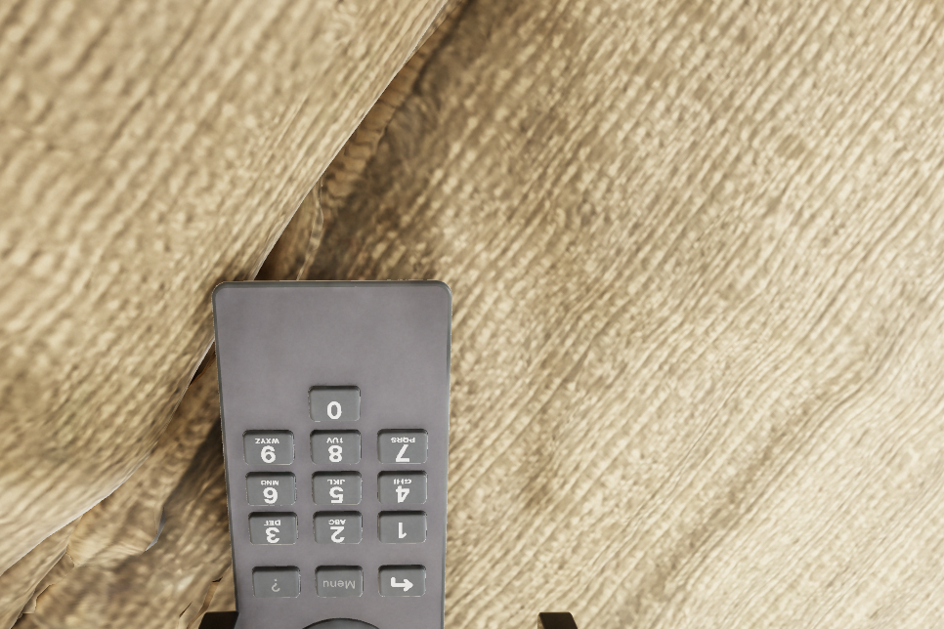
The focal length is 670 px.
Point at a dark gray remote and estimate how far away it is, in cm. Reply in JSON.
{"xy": [358, 543], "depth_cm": 14.1}
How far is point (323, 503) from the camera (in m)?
0.137
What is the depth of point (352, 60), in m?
0.127
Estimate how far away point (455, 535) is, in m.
0.166
